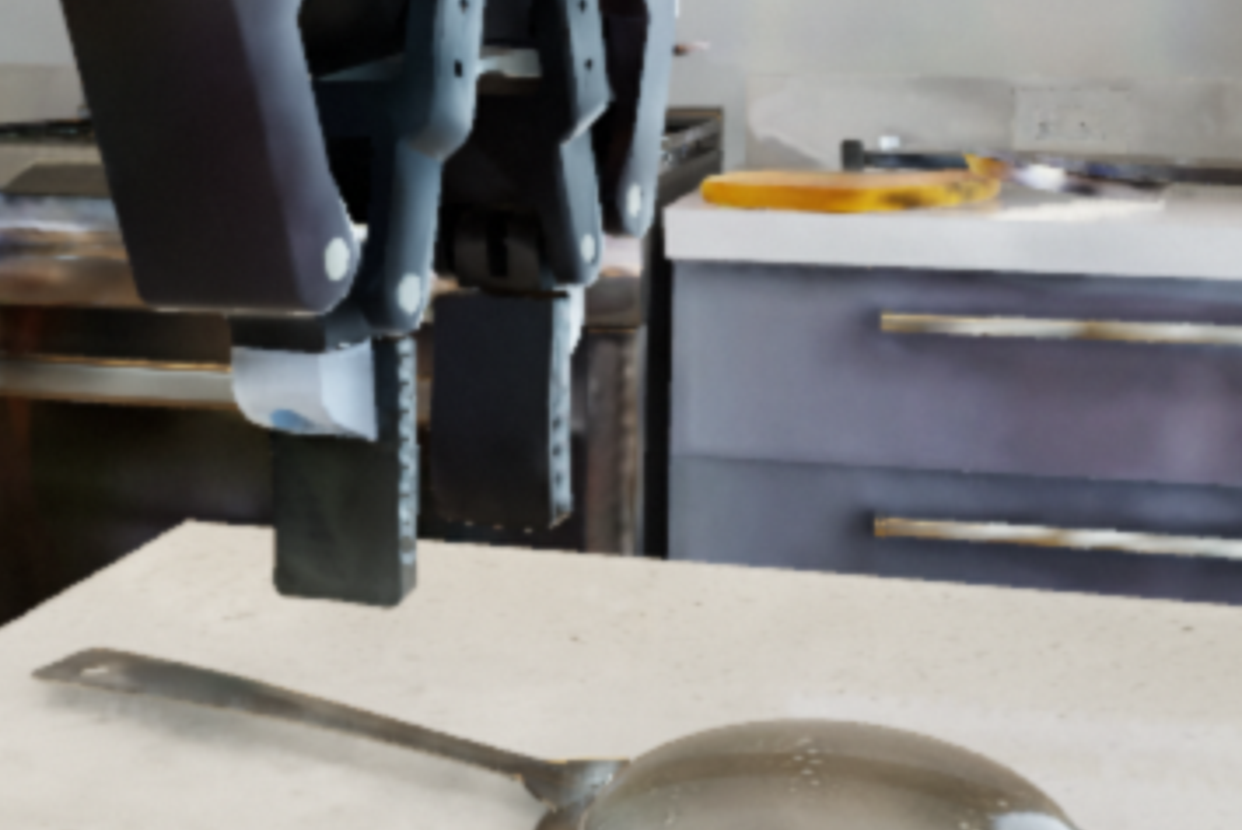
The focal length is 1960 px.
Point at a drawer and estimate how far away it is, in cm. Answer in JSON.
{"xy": [928, 337], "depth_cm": 148.4}
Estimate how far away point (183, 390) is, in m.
1.509
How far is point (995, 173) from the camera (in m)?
1.616
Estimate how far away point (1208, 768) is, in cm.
30.3
